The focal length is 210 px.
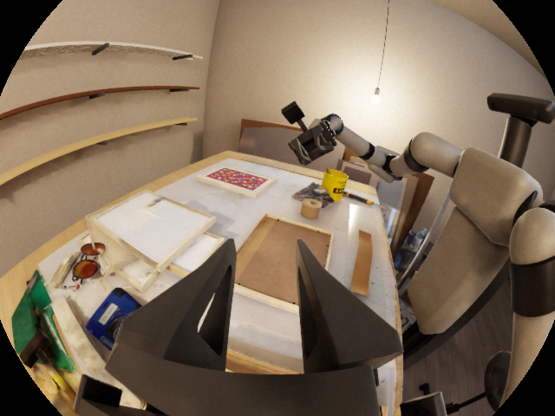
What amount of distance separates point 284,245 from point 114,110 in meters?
1.748

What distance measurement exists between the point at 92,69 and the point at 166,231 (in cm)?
157.8

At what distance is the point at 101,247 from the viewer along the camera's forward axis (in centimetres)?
37.7

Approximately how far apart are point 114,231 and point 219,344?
480mm

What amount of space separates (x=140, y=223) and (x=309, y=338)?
51.0 cm

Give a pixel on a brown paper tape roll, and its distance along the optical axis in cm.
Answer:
(310, 205), 68.9 cm

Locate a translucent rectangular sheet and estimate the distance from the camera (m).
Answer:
[377,292], 0.439 m

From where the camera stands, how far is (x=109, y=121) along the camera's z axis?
1.180 meters

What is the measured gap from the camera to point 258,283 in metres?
0.421

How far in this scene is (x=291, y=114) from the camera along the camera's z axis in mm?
444

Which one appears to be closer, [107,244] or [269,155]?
[107,244]

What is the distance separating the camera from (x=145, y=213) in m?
0.481

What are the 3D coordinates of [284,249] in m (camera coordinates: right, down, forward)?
(0.019, 0.108, 0.534)

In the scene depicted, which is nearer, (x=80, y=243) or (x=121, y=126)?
(x=80, y=243)

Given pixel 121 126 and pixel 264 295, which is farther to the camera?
pixel 121 126

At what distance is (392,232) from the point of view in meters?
1.659

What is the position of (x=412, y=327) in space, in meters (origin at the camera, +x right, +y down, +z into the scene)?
(0.443, 0.391, 0.495)

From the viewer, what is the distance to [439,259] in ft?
1.180

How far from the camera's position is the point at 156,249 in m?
0.384
